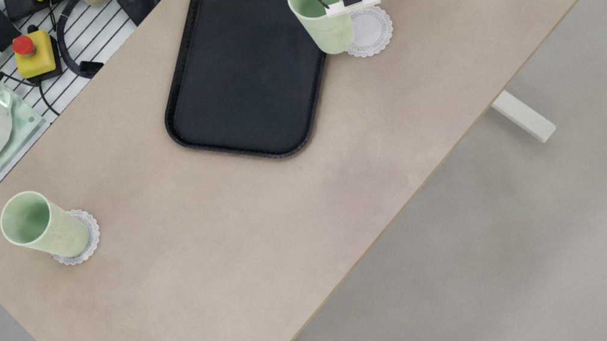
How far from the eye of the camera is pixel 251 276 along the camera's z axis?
148.1 cm

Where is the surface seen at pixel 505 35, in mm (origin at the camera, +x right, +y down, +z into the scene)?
(337, -224, 1504)

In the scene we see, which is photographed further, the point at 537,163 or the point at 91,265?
the point at 537,163

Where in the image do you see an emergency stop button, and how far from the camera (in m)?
[40, 47], 1.794 m

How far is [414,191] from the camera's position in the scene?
57.61 inches

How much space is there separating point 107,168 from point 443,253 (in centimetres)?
104.6

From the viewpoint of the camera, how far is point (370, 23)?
1561mm

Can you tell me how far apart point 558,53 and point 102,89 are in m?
1.312

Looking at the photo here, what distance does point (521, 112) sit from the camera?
232.3cm

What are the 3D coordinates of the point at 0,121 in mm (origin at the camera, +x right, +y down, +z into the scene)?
(-591, -96, 1763)

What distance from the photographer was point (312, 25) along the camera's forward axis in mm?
1390

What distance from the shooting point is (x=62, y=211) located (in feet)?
4.819

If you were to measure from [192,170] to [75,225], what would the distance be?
8.57 inches

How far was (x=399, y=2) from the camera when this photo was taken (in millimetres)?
1562

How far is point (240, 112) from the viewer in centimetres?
156.3

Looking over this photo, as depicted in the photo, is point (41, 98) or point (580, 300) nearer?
point (41, 98)

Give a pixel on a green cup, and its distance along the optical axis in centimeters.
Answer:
(47, 231), 140.5 centimeters

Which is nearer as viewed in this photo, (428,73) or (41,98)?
(428,73)

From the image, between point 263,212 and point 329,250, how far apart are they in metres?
0.130
